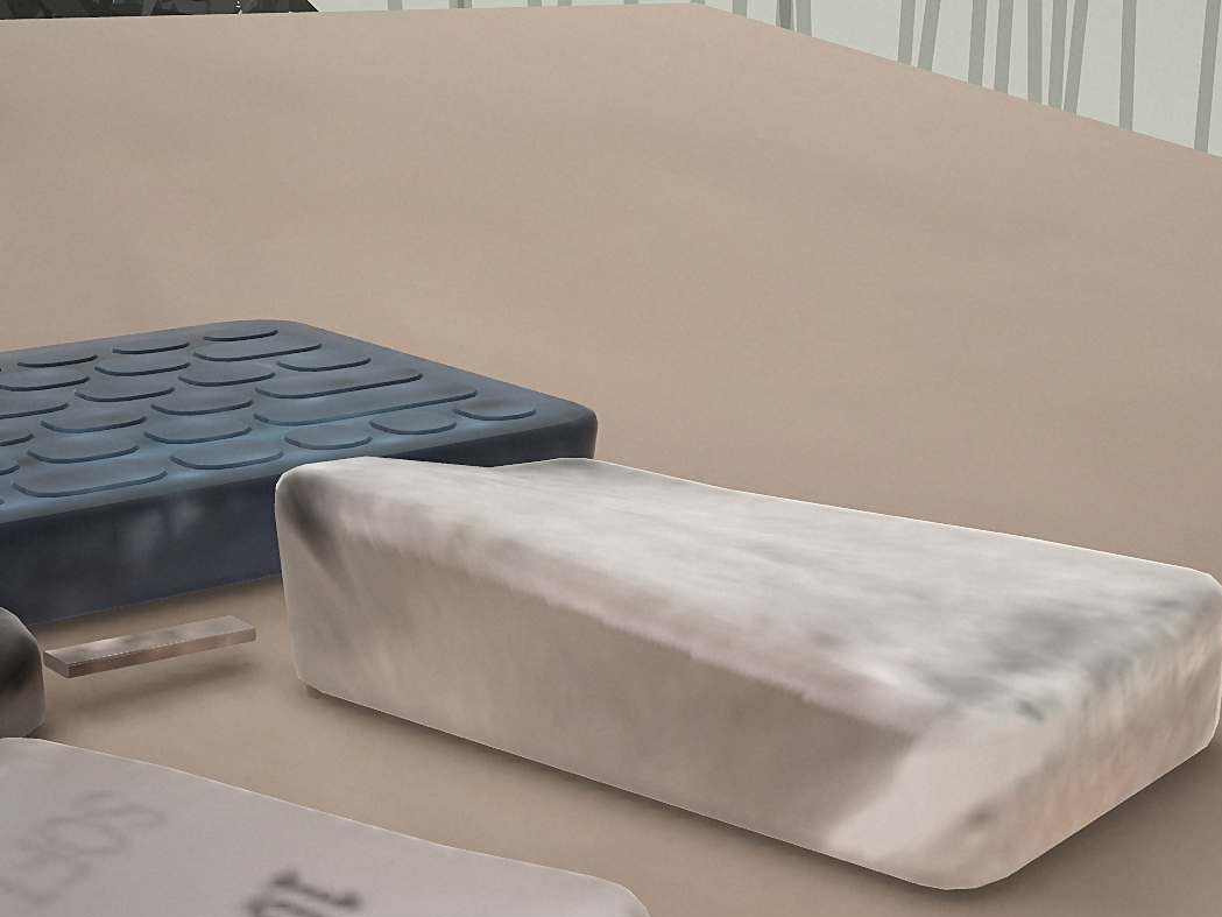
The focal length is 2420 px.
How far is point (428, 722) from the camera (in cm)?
29.4
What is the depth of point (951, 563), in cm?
29.2
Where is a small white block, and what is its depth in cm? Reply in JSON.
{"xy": [699, 681], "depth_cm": 26.3}
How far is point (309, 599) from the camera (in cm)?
30.2
